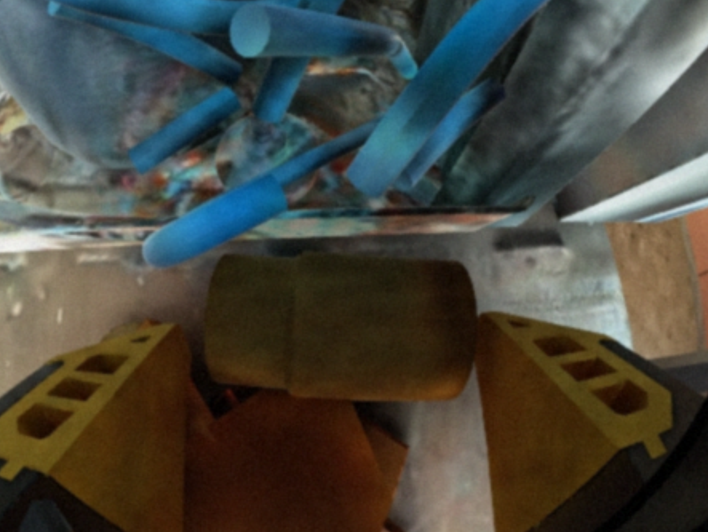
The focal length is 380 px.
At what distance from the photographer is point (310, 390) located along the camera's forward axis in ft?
0.300

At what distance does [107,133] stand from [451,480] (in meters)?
0.161

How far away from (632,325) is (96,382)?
3.949 feet

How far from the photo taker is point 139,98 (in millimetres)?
85

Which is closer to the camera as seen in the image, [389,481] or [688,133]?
[688,133]

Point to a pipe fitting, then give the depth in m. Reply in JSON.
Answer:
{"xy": [376, 339], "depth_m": 0.087}

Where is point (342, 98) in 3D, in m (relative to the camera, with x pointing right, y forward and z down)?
(-0.004, 0.145, -0.070)

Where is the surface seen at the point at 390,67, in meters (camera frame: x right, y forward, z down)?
(0.019, 0.161, -0.094)

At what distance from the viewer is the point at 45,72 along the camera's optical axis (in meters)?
0.064

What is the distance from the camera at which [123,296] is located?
122 mm

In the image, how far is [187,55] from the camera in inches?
2.26

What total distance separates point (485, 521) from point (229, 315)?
0.385 ft

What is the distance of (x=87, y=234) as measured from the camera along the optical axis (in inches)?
3.77

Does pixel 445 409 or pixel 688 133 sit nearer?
pixel 688 133

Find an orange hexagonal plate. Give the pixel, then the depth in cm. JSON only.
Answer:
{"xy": [258, 531], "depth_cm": 7.9}

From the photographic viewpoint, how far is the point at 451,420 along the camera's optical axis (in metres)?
0.122

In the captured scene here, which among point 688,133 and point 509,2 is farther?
point 688,133

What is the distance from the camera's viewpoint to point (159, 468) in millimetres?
68

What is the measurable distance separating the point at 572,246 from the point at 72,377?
0.179m
